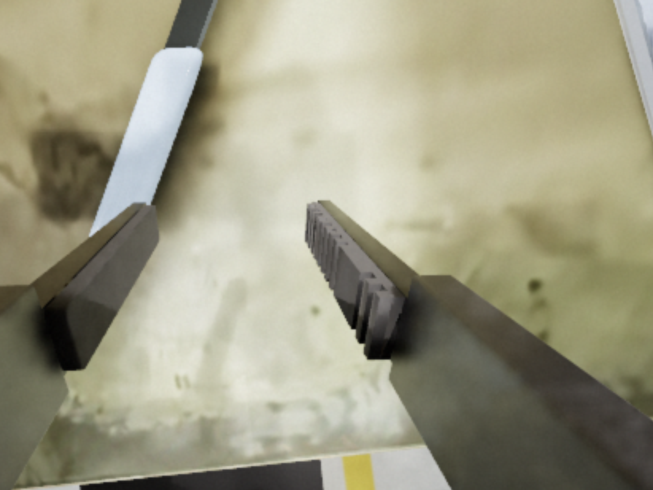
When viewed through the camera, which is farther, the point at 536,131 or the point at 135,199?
the point at 536,131

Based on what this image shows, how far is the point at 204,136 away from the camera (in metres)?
0.163

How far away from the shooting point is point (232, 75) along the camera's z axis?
0.165 meters

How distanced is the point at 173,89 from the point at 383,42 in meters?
0.113

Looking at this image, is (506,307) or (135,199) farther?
(506,307)

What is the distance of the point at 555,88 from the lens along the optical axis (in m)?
0.200

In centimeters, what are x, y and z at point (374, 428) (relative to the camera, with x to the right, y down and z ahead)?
(2.1, 10.3, 18.4)

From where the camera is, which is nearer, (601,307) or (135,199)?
(135,199)

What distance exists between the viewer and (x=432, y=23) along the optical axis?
18.7 centimetres

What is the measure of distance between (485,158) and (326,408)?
0.524 feet

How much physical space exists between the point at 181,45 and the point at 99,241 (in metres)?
0.142

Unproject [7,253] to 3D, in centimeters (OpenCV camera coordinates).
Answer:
(-18.4, 0.5, 14.0)

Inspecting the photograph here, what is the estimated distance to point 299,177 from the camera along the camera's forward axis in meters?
0.173

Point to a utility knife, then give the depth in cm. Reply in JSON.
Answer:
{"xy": [189, 34], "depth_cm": 15.1}

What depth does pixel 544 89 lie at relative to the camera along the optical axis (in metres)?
0.199

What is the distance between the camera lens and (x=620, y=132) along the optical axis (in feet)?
0.679

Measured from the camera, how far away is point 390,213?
184 millimetres

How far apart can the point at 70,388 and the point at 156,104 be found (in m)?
0.166
